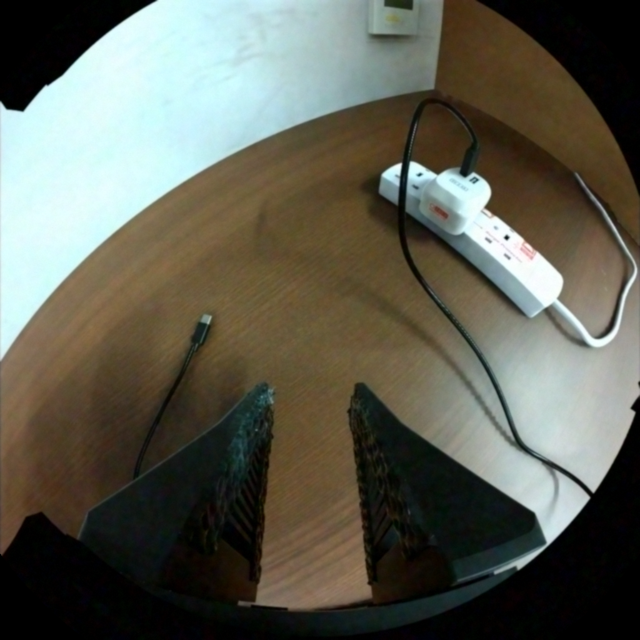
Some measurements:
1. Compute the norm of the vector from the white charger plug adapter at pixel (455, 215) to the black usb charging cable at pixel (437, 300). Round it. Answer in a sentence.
It comes to 0.08 m.
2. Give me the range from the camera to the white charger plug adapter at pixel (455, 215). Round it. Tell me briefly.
Depth: 0.19 m.
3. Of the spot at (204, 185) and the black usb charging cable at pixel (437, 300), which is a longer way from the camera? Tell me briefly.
Farther: the spot at (204, 185)
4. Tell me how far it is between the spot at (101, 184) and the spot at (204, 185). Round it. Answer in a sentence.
It comes to 0.13 m.
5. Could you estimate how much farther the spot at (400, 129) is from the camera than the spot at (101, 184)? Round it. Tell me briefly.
Approximately 0.11 m.
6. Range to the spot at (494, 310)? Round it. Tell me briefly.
Around 0.20 m.
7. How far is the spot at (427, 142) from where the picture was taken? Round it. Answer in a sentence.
I'd estimate 0.31 m.
